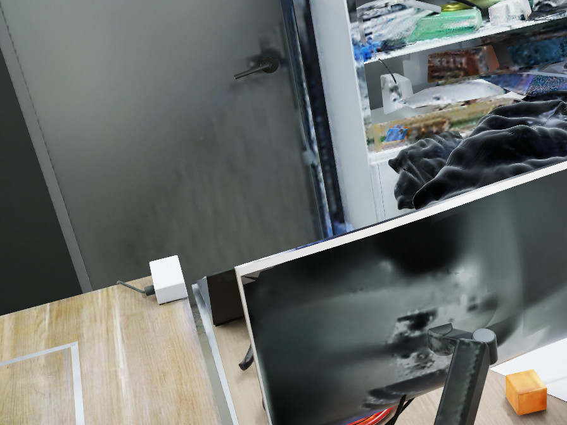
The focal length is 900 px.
From the viewpoint, the point at <117, 357> is farther than the orange cube @ <529, 391> by approximately 0.34 m.
From the viewpoint, the point at <381, 211> is farther than the point at <370, 363> by approximately 1.79 m.
From the viewpoint, the point at <371, 11> is farther than the point at <161, 270> by approximately 0.72 m.
From the viewpoint, the point at <183, 210> is farther than the point at <196, 336> by approximately 1.50 m.
